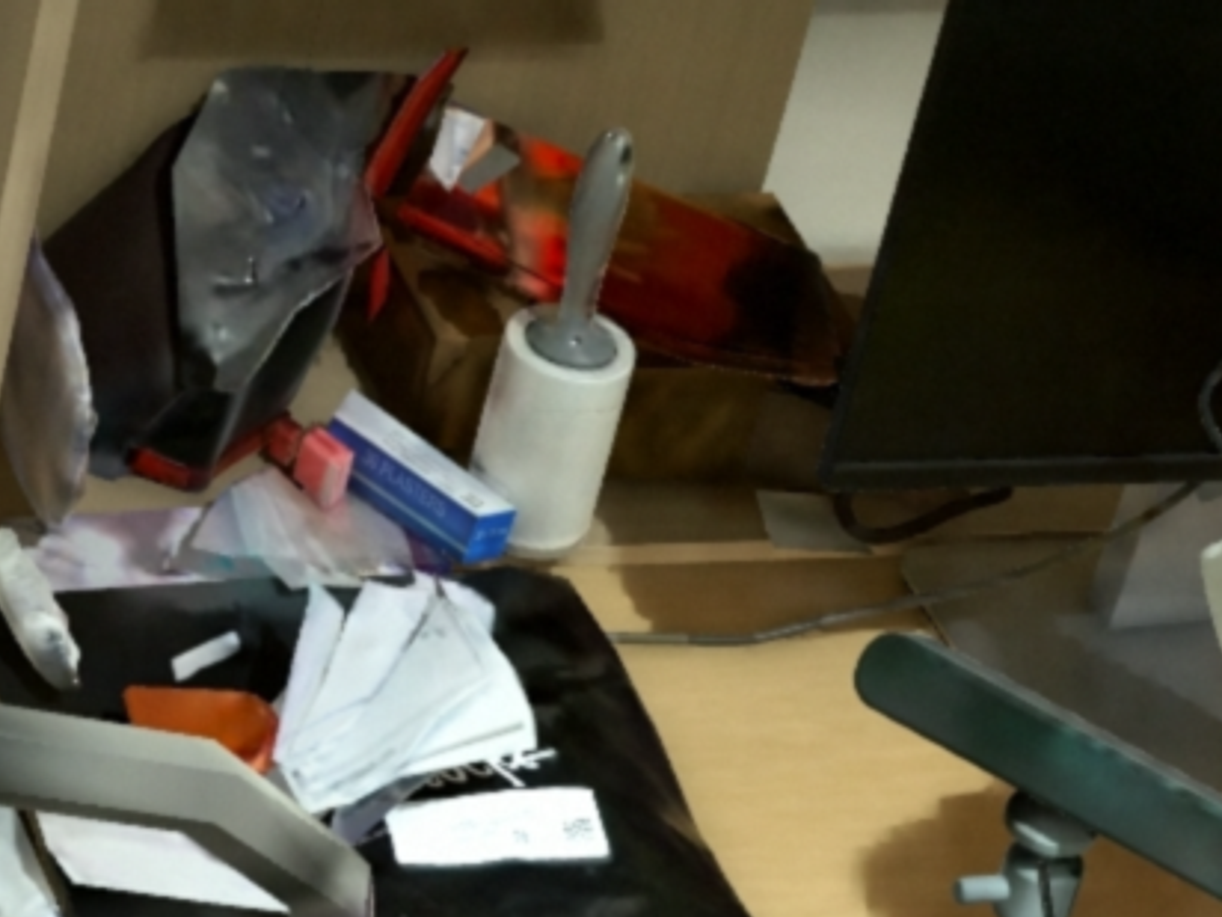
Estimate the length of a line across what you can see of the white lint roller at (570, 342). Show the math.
True size ≈ 6.4 cm
Opposite edges: (507, 325), (634, 360)
Size in the image = √((634 − 507)² + (360 − 325)²) = 132 px
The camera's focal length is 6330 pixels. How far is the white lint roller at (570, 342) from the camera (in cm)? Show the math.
Distance = focal length × true size / size in the image = 6330 × 6.4 / 132 = 306.9 cm
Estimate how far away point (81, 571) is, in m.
3.022
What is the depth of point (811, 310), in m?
3.194
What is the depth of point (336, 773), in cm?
285.8
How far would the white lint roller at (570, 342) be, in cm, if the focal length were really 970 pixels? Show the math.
Distance = focal length × true size / size in the image = 970 × 6.4 / 132 = 47.0 cm
